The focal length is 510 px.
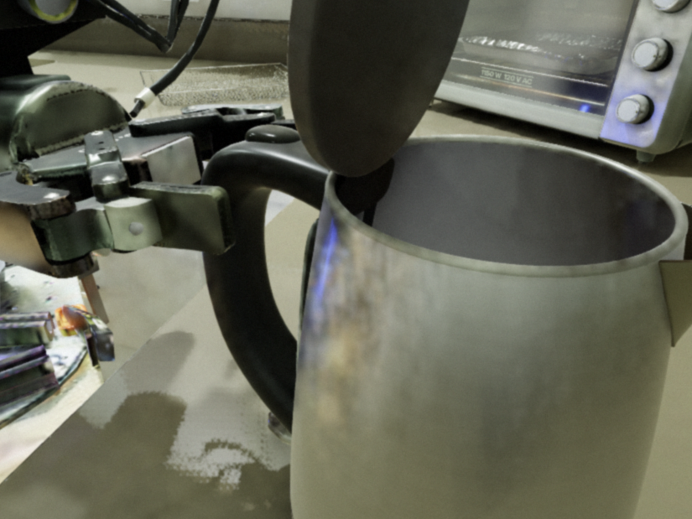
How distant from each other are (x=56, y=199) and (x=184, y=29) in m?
1.411

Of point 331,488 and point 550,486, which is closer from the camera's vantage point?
point 550,486

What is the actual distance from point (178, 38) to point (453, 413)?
59.49 inches

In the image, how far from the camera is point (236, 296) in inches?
9.26

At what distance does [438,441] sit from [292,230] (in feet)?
1.337

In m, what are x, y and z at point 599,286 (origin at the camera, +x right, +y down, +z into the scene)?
(0.058, 0.006, 0.116)

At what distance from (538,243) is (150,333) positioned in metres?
1.019

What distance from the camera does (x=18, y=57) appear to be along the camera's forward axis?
10.36 inches

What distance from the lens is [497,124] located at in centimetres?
87.4

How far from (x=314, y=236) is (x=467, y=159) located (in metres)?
0.070

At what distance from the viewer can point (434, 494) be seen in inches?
5.52

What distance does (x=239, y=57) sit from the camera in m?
1.382

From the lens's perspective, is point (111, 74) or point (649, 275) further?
point (111, 74)

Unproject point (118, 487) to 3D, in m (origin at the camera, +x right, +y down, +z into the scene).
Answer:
(-0.119, 0.119, 0.268)

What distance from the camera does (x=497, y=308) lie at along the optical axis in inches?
4.64

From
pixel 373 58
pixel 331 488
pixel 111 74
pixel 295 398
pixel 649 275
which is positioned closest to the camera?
pixel 649 275

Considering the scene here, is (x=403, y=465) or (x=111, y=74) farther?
(x=111, y=74)

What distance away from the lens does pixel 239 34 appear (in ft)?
4.436

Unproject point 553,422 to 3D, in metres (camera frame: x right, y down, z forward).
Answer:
(0.052, 0.041, 0.127)

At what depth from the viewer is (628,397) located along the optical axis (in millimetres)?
133

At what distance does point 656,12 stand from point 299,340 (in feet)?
2.128

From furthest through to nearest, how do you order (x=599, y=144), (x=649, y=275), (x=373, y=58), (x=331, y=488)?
(x=599, y=144), (x=331, y=488), (x=373, y=58), (x=649, y=275)

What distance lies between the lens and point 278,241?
50.5 centimetres
